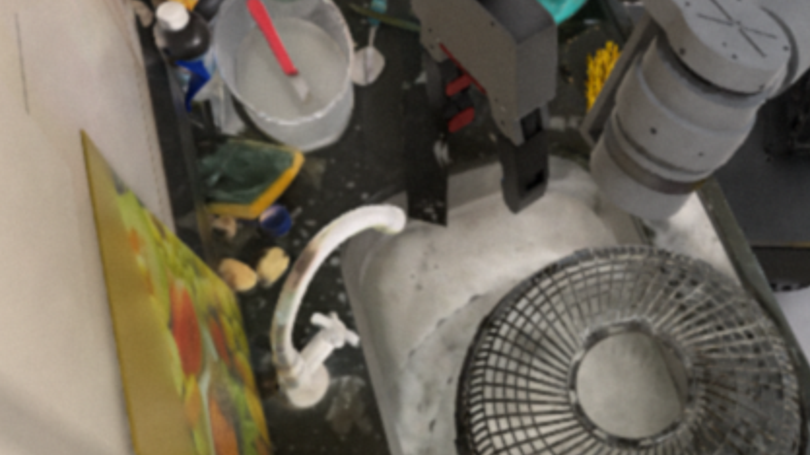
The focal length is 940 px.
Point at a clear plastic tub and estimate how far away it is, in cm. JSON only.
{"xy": [321, 28], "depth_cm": 116.0}
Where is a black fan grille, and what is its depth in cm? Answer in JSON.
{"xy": [781, 415], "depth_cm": 88.0}
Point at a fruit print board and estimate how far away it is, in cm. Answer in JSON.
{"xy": [156, 308], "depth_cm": 74.1}
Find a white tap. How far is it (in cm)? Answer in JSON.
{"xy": [290, 387], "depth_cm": 93.3}
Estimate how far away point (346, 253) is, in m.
1.070
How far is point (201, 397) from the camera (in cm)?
77.6
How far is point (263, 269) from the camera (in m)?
1.009
